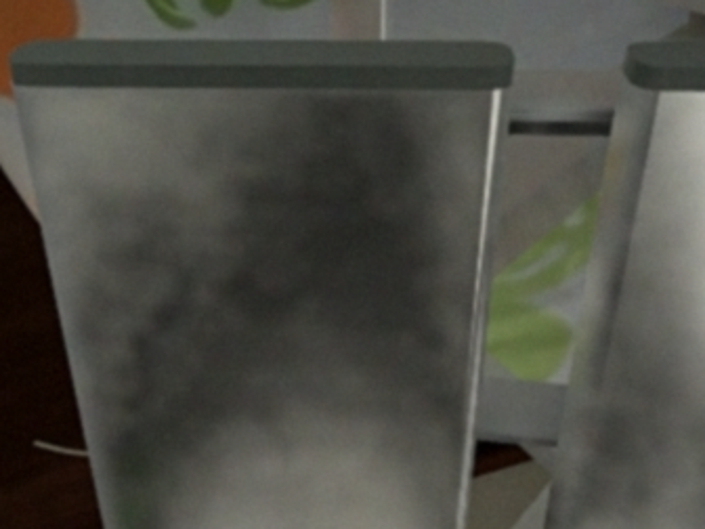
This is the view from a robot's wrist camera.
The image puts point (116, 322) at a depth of 11.6 cm.
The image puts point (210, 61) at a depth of 10.0 cm.
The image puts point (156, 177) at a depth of 10.6 cm.
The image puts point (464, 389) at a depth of 11.9 cm.
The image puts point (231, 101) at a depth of 10.1 cm.
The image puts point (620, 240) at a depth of 10.9 cm.
